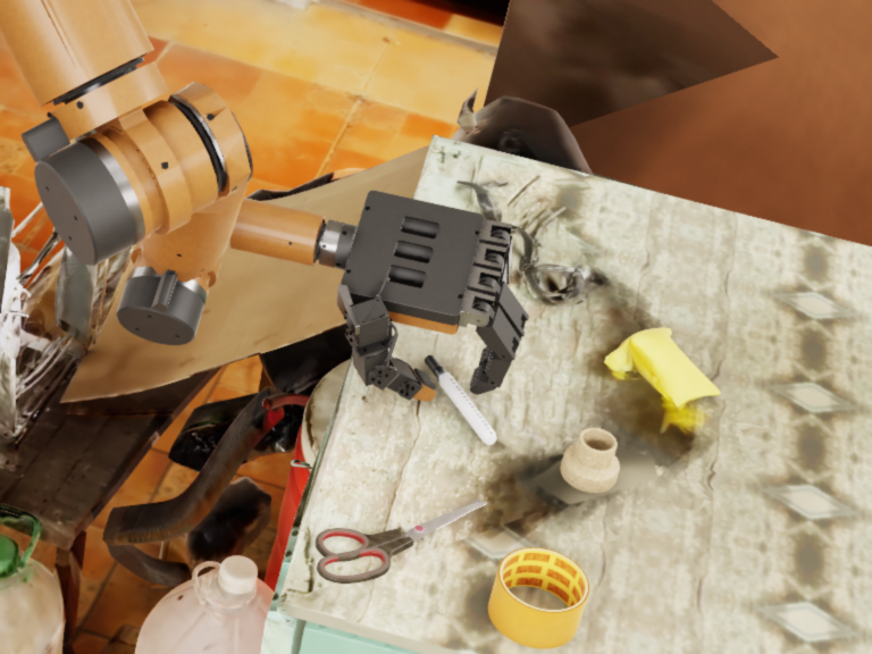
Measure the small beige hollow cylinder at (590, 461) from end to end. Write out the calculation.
Actual size ≈ 6.2 cm
Edges: (590, 428), (590, 492)
Size in the image = 492 - 428 = 64 px
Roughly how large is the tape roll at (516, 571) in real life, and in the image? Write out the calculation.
Actual size ≈ 9.2 cm
Edges: (523, 644), (553, 550)
Size in the image = √((553 - 523)² + (644 - 550)²) = 99 px
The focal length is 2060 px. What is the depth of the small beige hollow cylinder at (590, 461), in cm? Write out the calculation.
Depth = focal length × actual size / size in the image = 2060 × 6.2 / 64 = 199.6 cm
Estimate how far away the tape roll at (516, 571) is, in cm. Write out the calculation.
Depth = focal length × actual size / size in the image = 2060 × 9.2 / 99 = 191.4 cm
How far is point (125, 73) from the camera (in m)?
1.70
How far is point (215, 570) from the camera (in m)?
2.32
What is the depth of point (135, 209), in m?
1.68
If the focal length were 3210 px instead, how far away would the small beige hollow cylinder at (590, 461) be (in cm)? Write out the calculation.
Depth = focal length × actual size / size in the image = 3210 × 6.2 / 64 = 311.0 cm
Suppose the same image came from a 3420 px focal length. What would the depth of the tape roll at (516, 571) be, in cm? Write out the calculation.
Depth = focal length × actual size / size in the image = 3420 × 9.2 / 99 = 317.8 cm
